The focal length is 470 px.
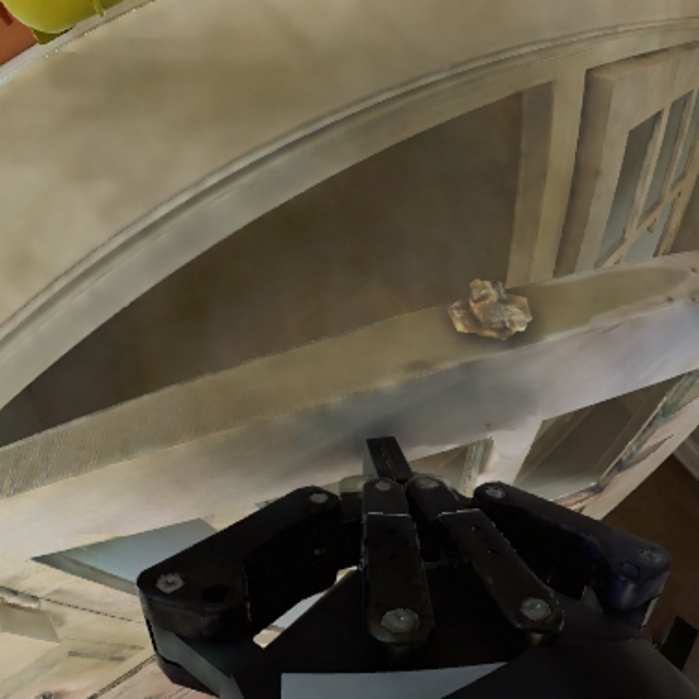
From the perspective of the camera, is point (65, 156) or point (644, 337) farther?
point (644, 337)

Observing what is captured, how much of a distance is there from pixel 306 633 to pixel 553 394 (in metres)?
0.139

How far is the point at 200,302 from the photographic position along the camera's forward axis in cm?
58.5

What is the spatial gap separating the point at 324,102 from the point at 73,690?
549mm

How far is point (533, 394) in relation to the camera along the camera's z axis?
16.9 cm

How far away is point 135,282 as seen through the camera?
178 mm

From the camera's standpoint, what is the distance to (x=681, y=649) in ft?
2.153

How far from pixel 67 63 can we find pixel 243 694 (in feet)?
0.483

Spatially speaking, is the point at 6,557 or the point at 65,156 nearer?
the point at 65,156

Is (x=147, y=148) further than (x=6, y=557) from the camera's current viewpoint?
No

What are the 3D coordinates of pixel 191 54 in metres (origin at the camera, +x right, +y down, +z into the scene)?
(-0.043, -0.089, 0.115)

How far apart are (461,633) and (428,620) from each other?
10 mm

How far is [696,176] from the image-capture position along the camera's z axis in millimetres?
651

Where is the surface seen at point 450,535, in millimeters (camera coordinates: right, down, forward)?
(23, 39, 95)

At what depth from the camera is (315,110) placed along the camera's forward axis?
15.4 centimetres

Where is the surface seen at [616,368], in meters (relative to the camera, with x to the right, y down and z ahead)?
(0.109, 0.004, 0.171)

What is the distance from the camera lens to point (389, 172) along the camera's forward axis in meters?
0.703

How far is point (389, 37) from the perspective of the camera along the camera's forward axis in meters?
0.151

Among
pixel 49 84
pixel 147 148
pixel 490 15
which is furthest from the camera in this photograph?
pixel 490 15

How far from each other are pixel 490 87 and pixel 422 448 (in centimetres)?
20.9

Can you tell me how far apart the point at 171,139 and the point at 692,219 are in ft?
3.073

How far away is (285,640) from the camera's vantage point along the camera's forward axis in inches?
2.73

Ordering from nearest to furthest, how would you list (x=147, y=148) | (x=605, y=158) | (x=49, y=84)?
(x=49, y=84)
(x=147, y=148)
(x=605, y=158)
